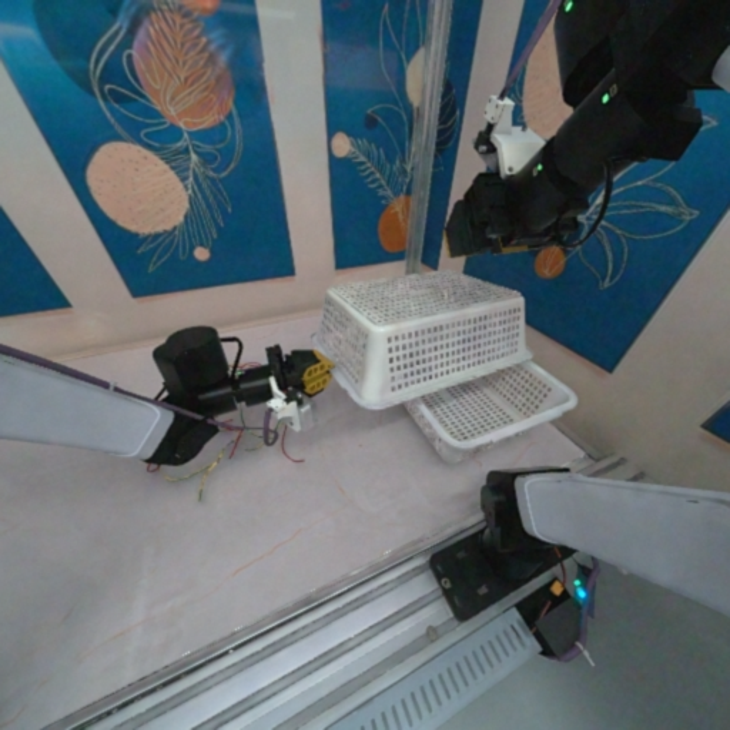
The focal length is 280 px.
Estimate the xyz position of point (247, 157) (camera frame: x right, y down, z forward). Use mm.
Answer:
(-271, -478, 642)

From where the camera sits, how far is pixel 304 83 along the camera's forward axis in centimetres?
60.8

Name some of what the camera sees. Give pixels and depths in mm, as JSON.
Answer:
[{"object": "white basket", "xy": [375, 378], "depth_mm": 371}]

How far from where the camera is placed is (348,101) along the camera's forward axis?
0.66 m

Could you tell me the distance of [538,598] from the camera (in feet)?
1.24

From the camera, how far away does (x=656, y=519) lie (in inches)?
6.34

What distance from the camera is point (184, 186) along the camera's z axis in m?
0.63

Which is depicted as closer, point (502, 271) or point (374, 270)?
point (502, 271)

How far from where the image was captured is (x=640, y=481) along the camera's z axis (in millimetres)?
462

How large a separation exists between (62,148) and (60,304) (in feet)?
1.10

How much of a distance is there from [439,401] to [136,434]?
19.77 inches

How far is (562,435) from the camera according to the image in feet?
1.75

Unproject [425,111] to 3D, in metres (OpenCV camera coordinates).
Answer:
(0.153, -0.638, 0.702)

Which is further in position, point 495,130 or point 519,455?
point 519,455

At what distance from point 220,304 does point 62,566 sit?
0.62 metres

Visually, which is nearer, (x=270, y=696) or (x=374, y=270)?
(x=270, y=696)

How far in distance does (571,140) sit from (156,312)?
2.969ft

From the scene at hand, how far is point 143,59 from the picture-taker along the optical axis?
509 mm
